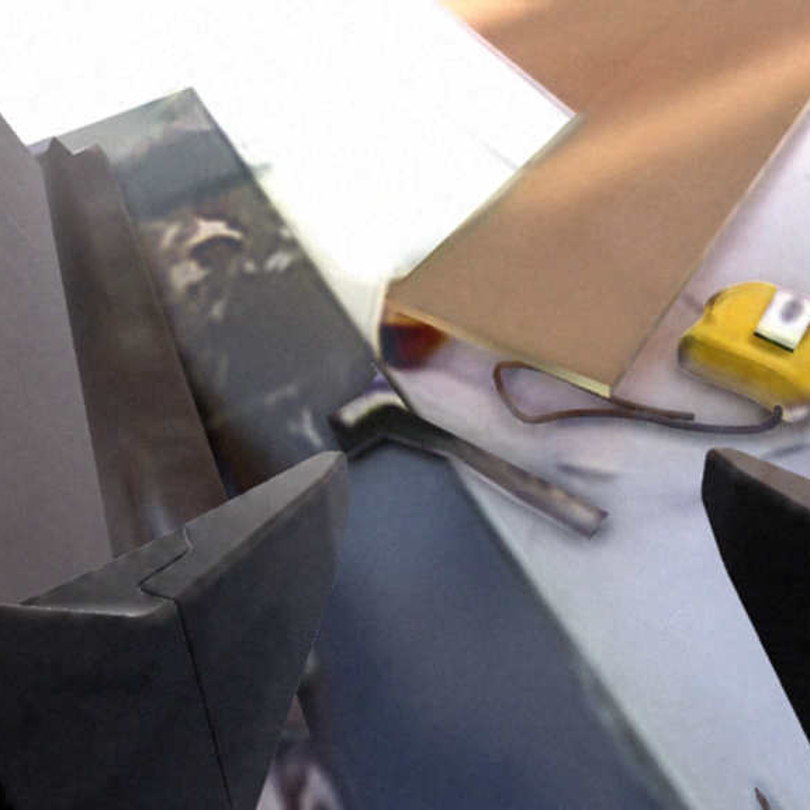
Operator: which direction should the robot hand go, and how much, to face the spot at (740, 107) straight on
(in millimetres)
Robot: 162 mm to the right and 80 mm up to line up with the spot at (740, 107).
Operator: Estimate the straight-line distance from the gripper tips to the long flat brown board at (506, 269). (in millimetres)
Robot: Estimated at 233 mm.
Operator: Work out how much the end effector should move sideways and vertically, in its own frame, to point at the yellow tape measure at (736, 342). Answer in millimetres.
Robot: To center the yellow tape measure at (736, 342) on the tool axis, the gripper moves 114 mm to the right and 31 mm down.
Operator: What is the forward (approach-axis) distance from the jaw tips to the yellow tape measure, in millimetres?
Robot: I'd say 185 mm.
